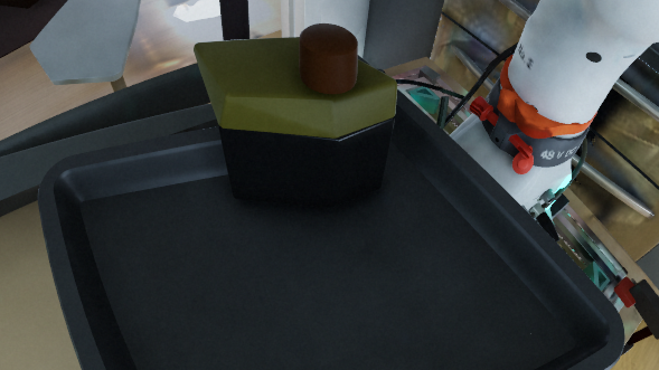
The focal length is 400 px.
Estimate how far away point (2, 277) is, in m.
0.400
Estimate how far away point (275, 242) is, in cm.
30.9
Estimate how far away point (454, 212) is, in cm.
33.9
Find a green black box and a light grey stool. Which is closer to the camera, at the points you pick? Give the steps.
Green black box: pixel (270, 117), depth ~ 25.7 cm
Light grey stool: pixel (74, 35), depth ~ 92.9 cm
Comparison: 25.7 < 92.9
Answer: green black box
